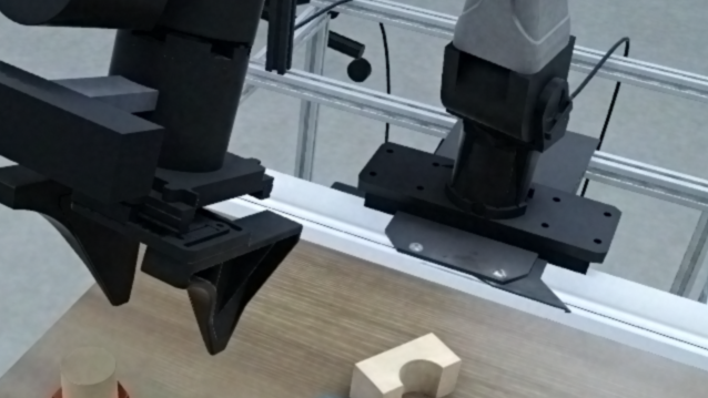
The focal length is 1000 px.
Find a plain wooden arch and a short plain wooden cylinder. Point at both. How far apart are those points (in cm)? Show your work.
Plain wooden arch: at (423, 369), depth ≈ 62.0 cm
Short plain wooden cylinder: at (92, 367), depth ≈ 53.5 cm
Gap across the image ≈ 19.1 cm
Depth gap = 62.0 - 53.5 = 8.5 cm
Total distance = sqrt(gap across the image^2 + depth gap^2) = sqrt(19.1^2 + 8.5^2) = 20.9 cm
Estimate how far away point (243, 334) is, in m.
0.668
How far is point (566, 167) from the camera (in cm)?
86.6
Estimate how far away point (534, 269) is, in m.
0.757
